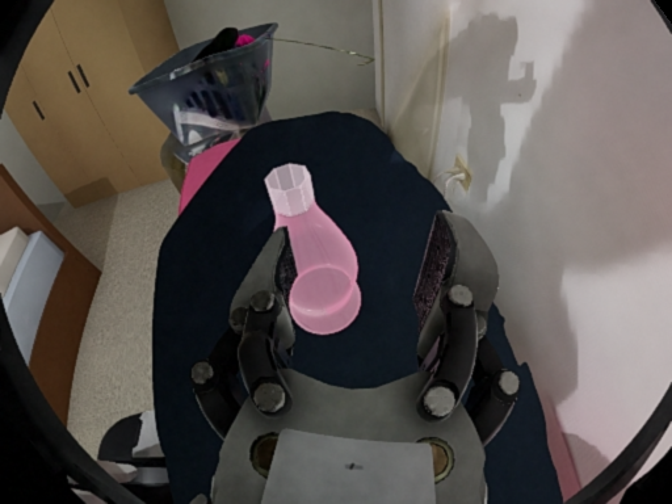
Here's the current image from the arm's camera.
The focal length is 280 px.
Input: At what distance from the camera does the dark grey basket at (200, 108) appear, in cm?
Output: 55.5 centimeters
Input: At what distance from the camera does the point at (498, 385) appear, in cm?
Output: 7.0 centimeters
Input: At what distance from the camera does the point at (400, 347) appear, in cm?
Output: 23.4 centimeters
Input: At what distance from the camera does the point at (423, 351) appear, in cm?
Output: 10.4 centimeters
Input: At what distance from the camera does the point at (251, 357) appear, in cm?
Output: 6.7 centimeters
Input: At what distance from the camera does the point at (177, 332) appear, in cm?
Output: 25.5 centimeters
